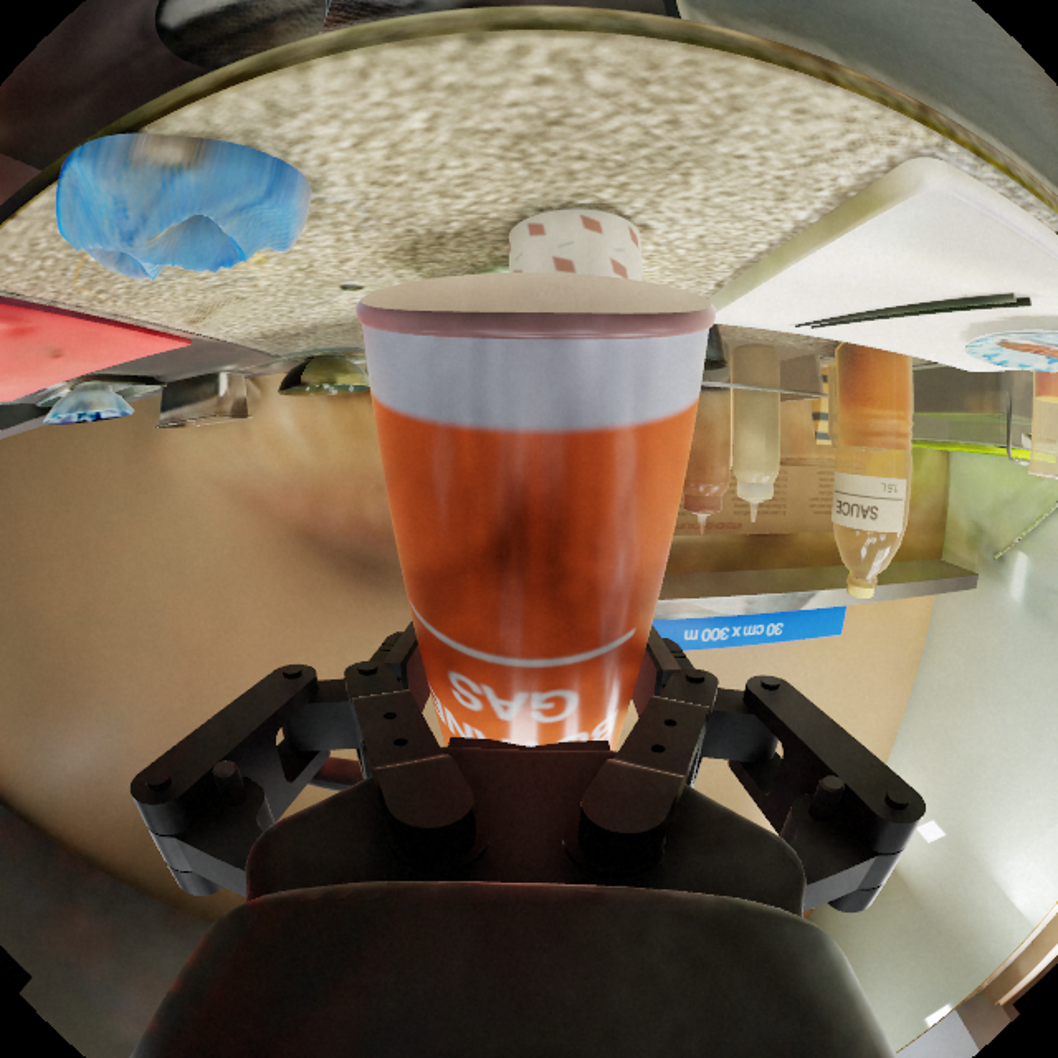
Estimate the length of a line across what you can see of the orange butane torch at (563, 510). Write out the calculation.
Real size: about 5.3 cm
Edges: (390, 507), (677, 513)
Size in pixels = sqrt((677 - 390)^2 + (513 - 507)^2) = 287 px
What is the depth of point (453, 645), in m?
0.096
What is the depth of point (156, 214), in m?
0.113
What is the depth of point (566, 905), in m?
0.024
